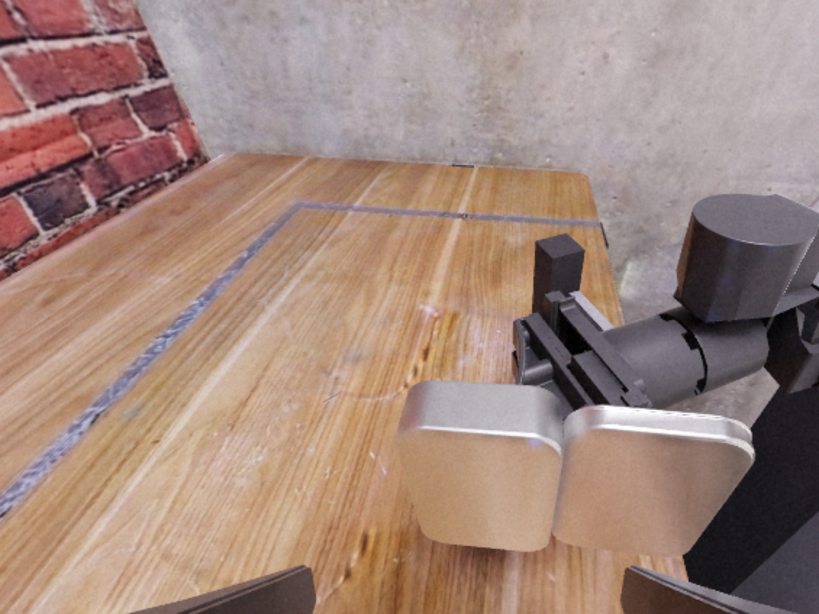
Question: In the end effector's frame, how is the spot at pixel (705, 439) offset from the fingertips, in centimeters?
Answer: Right 7.1 centimeters / up 1.7 centimeters / forward 3.3 centimeters.

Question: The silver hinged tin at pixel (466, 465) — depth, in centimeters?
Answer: 14.6 centimeters.

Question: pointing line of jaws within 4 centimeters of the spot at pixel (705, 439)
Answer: No.

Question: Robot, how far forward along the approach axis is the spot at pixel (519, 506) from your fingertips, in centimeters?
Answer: 5.3 centimeters.

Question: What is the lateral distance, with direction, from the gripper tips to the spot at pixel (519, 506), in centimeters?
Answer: Right 1.9 centimeters.

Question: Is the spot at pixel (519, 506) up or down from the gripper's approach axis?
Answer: Down.

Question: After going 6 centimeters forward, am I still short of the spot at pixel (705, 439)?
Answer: No.

